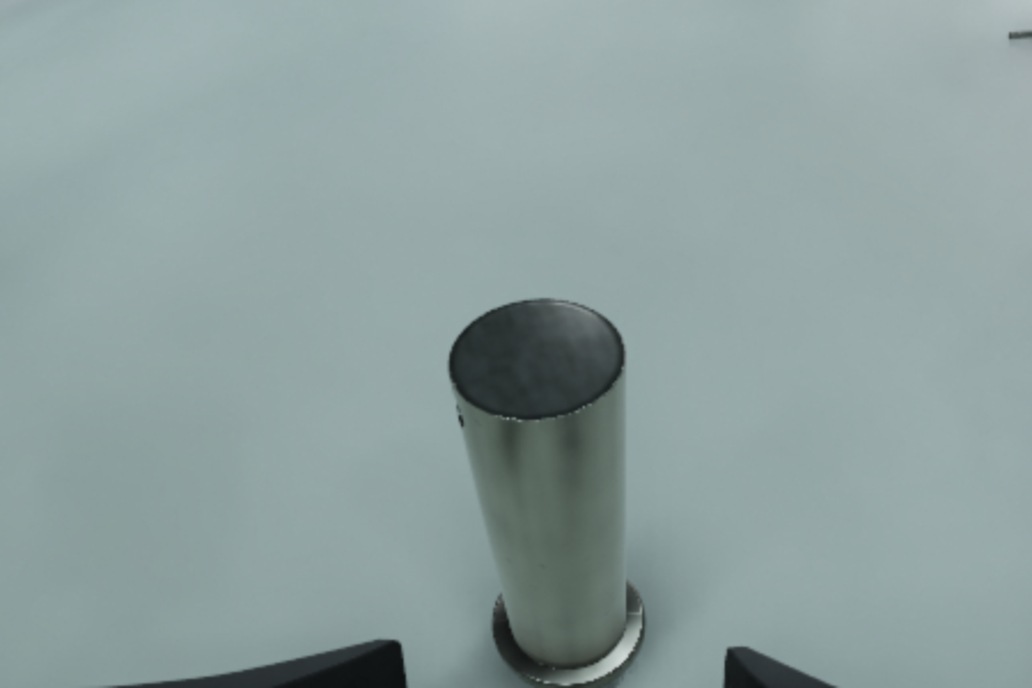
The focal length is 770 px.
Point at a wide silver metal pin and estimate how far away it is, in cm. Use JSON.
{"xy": [544, 434], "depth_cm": 7.8}
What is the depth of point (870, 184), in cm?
24.0
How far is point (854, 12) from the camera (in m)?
0.382
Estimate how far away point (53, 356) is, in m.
0.175
